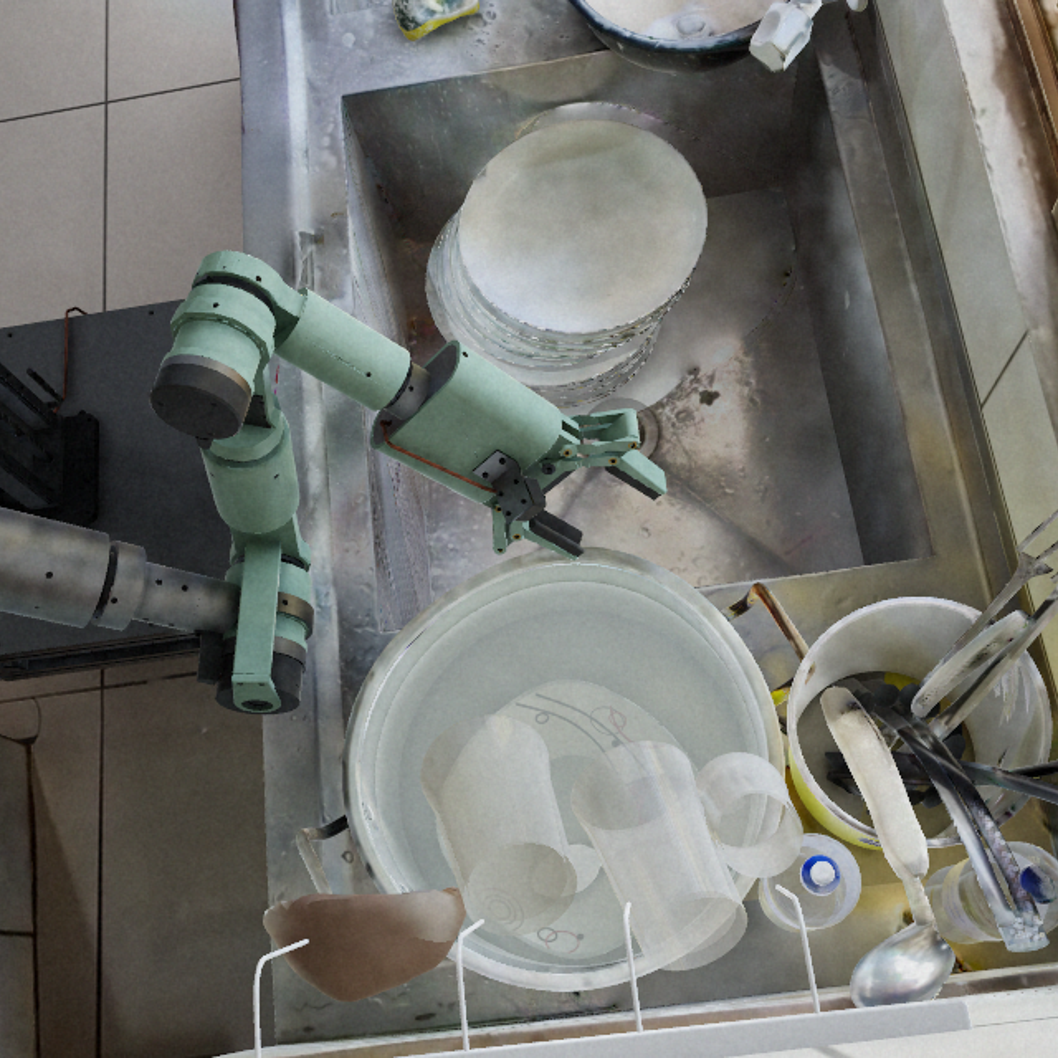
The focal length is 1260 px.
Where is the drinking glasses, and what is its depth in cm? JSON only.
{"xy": [670, 857], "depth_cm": 56.7}
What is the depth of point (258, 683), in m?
0.940
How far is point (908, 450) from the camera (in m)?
1.144
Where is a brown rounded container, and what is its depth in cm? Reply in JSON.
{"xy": [366, 939], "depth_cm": 61.7}
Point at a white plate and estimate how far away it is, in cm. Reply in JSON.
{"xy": [576, 240], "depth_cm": 138.2}
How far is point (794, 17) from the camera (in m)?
1.076
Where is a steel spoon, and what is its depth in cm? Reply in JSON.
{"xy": [901, 964], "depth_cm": 79.1}
